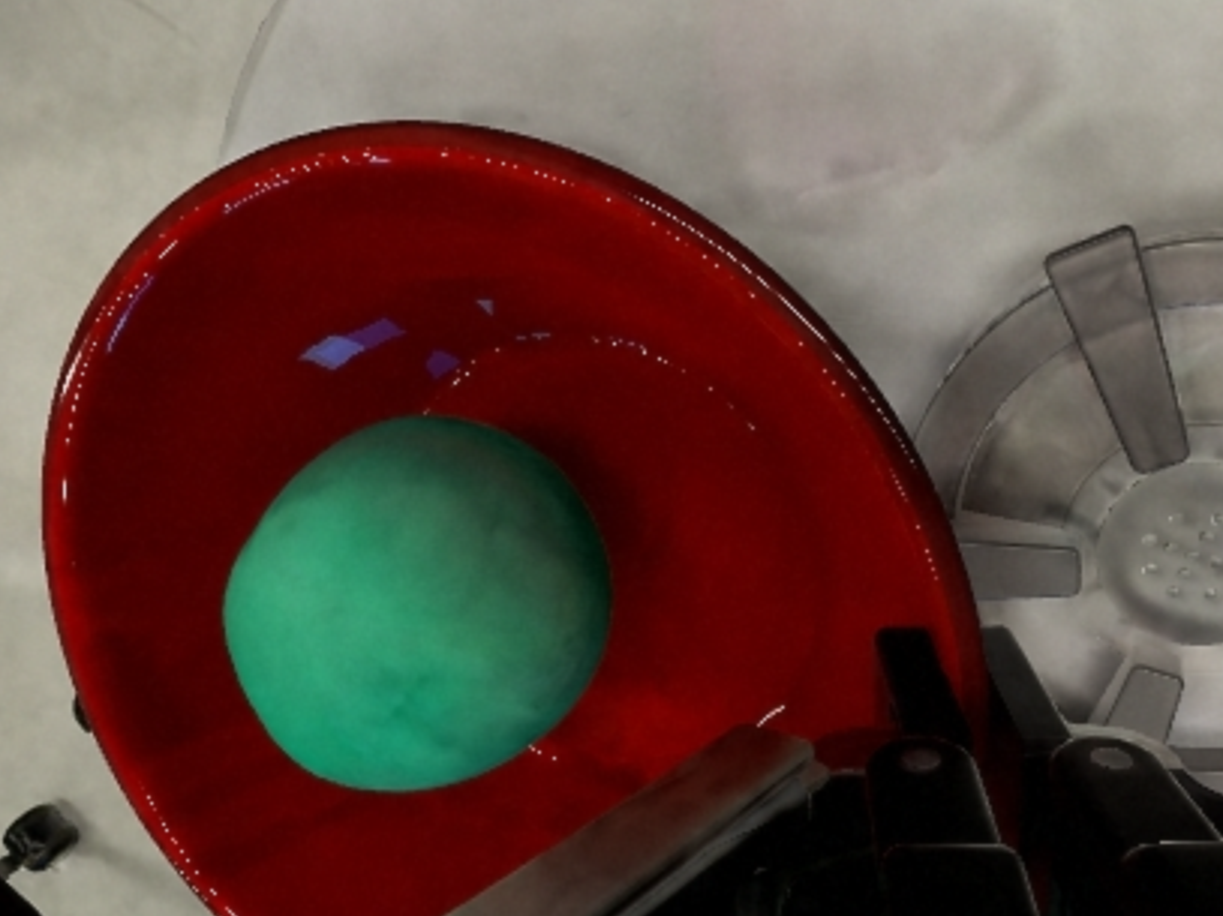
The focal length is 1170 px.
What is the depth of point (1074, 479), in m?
0.252
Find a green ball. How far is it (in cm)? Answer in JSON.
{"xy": [383, 566], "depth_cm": 17.2}
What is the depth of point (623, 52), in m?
0.265
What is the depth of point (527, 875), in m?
0.100
